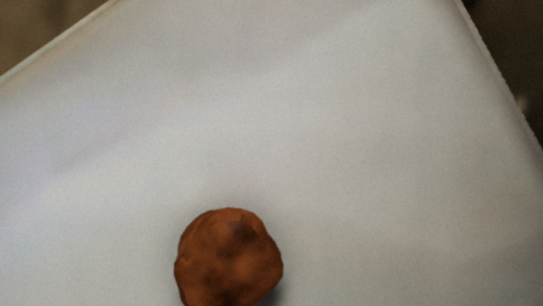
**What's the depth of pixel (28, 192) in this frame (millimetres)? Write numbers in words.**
one hundred forty-four millimetres

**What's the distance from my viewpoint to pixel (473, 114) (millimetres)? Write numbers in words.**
one hundred forty-six millimetres

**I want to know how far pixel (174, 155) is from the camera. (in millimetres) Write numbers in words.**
one hundred forty-four millimetres

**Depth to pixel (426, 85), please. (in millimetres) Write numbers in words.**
one hundred forty-four millimetres

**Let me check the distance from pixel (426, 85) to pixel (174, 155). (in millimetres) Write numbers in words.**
sixty-two millimetres

